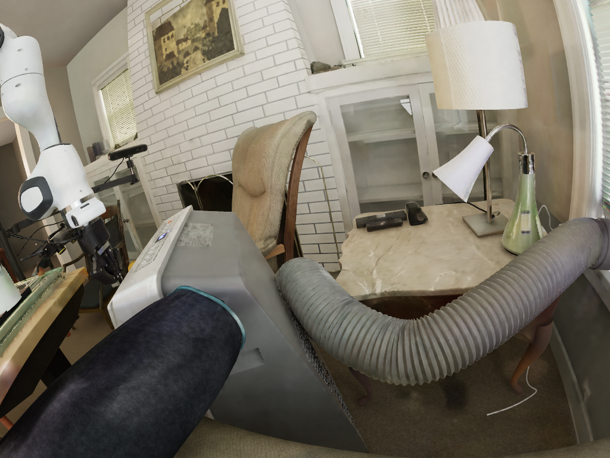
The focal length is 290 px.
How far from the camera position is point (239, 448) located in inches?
9.92

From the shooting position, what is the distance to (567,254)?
1.374 ft

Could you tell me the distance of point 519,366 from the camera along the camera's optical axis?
713 millimetres

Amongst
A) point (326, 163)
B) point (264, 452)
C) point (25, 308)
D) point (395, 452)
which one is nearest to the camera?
point (264, 452)

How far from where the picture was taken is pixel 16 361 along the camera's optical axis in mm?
333

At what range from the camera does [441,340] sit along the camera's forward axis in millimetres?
427

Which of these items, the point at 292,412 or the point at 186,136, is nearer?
the point at 292,412

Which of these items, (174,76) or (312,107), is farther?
(174,76)

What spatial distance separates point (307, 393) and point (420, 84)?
4.699 feet

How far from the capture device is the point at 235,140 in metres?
1.75

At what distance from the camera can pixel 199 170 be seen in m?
1.94

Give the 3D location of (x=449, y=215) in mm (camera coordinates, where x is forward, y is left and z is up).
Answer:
(963, -523, 48)

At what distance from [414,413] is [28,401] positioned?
2.23m

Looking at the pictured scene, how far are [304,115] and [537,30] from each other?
102.5 centimetres

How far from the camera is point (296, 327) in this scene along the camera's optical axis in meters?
0.68

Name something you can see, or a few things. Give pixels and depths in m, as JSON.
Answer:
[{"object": "grey exhaust hose", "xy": [338, 323], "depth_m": 0.540}, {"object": "table lamp", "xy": [495, 74], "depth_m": 0.523}, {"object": "green desk lamp", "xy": [526, 222], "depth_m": 0.596}, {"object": "black remote control", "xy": [358, 221], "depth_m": 1.041}, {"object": "beige chair", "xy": [257, 185], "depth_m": 1.130}, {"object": "long remote control", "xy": [414, 211], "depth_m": 0.993}]

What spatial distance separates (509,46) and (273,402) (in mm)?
979

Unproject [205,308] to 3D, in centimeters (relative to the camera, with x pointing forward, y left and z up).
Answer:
(30.1, 11.1, -8.7)
